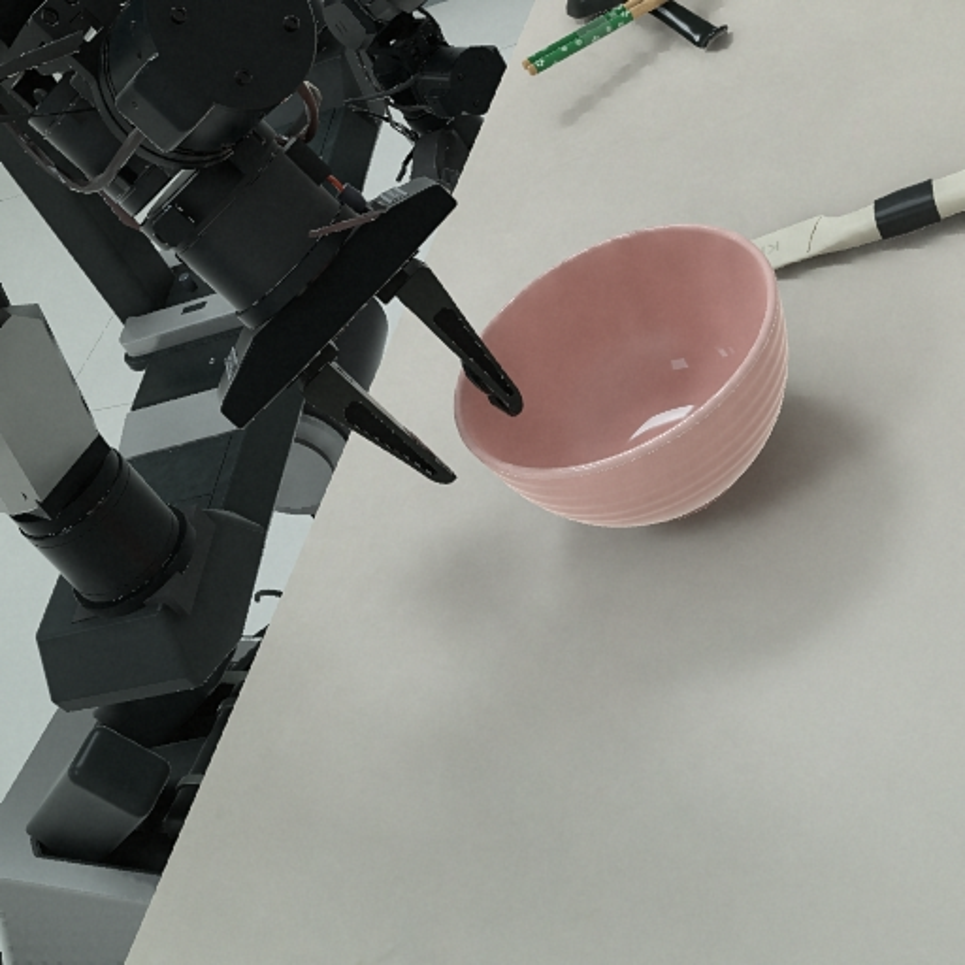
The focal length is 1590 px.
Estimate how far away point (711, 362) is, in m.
0.694
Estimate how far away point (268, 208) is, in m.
0.576
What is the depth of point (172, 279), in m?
1.345
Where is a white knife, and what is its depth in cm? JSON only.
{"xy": [834, 234], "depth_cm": 72.7}
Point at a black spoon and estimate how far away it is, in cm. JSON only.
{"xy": [694, 29], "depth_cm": 92.3}
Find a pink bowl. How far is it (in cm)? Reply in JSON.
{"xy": [624, 415], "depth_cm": 70.7}
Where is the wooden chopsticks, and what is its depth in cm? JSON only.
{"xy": [555, 53], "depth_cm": 92.7}
